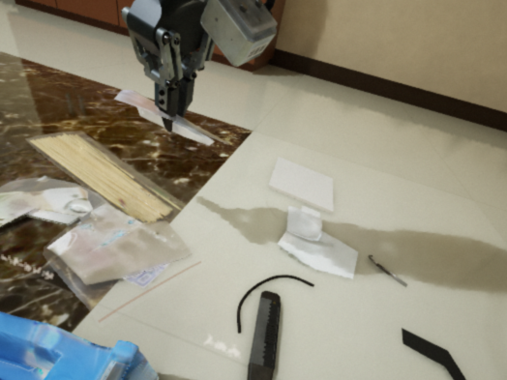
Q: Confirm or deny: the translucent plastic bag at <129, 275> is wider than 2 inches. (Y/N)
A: Y
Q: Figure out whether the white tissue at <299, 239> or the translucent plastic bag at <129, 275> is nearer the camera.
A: the translucent plastic bag
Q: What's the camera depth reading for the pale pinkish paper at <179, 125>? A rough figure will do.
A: around 11 inches
